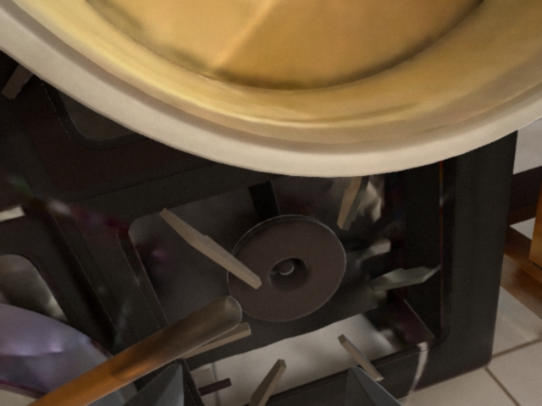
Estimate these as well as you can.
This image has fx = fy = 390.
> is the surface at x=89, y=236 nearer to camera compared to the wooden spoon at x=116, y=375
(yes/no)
No
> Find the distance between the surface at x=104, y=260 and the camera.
0.289 m
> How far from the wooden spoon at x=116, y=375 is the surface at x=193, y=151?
0.134 m
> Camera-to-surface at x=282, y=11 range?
0.192 m
